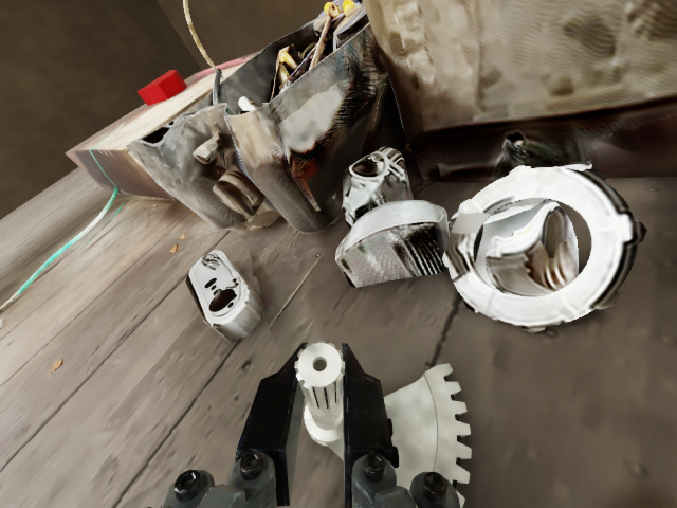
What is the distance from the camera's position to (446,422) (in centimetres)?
16.5

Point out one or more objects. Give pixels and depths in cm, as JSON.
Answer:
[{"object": "silver curved metal block", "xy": [415, 238], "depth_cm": 22.8}, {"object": "cream cord", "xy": [216, 70], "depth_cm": 54.4}, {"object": "large silver metal ring", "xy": [595, 201], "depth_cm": 16.8}, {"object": "grey oval cover", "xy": [216, 285], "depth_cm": 31.9}]

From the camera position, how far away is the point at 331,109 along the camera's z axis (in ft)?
0.963

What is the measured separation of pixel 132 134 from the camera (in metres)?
0.632

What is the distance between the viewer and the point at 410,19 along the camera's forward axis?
0.766 ft

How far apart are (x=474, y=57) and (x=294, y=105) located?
14.6 cm

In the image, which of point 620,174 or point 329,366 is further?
point 620,174

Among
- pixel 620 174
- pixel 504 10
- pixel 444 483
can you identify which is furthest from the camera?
pixel 620 174

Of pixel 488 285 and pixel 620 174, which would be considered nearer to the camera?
pixel 488 285

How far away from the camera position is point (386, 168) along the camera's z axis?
275 millimetres

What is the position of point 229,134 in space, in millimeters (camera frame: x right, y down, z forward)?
(-123, -134, 349)

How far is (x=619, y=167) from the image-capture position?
0.237 m

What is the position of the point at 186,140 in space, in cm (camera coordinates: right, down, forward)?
(-18.8, -14.1, 38.5)

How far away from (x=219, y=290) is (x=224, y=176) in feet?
0.477

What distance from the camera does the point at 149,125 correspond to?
0.640 m

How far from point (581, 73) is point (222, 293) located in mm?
333

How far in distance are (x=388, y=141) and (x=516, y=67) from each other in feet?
0.582

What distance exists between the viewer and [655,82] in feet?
0.630
